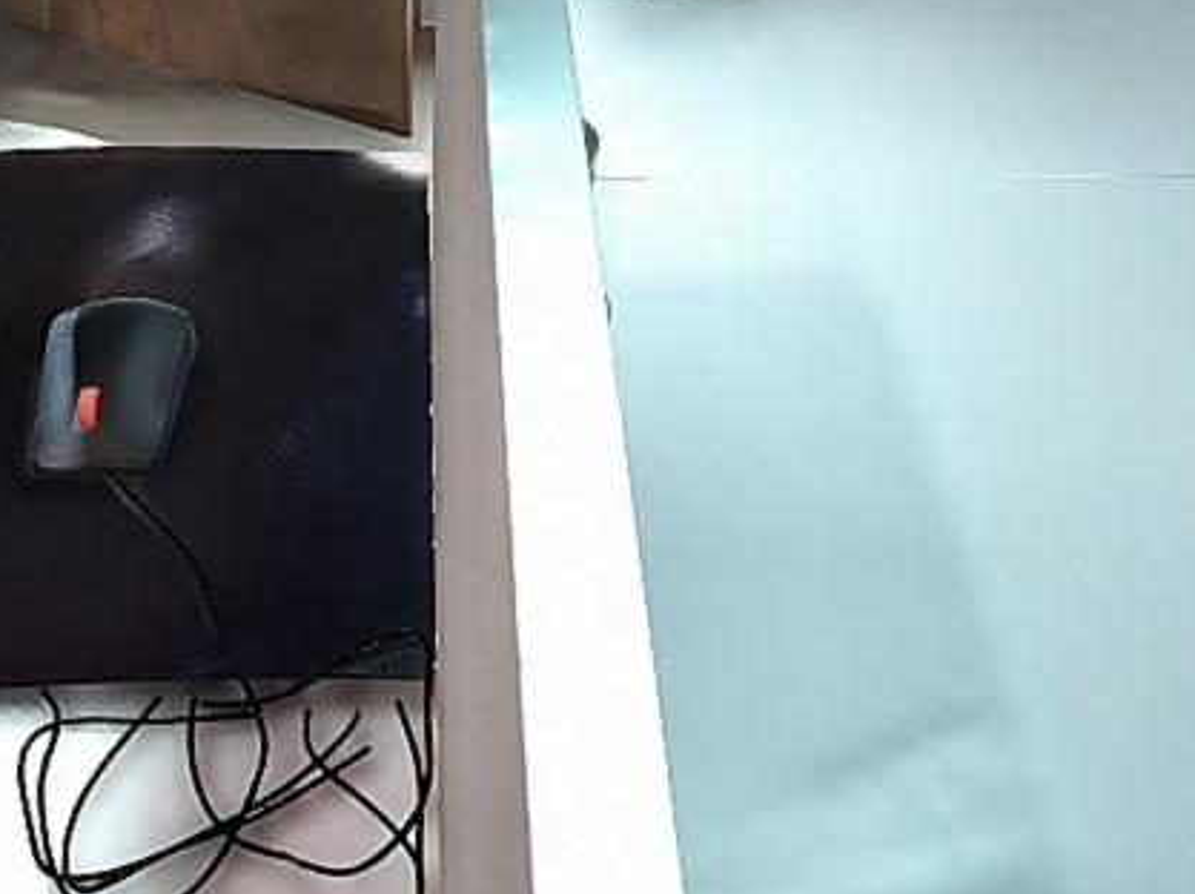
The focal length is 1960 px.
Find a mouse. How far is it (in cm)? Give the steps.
Pixel: (141, 371)
Edges: (43, 379), (179, 400)
Size in the image = sqrt((179 - 43)**2 + (400 - 379)**2) = 138 px
Actual size ~ 5.8 cm
Distance = focal length * actual size / size in the image = 1960 * 5.8 / 138 = 82.4 cm
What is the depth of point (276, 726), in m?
0.728
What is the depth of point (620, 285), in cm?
93.7
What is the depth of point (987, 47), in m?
1.104
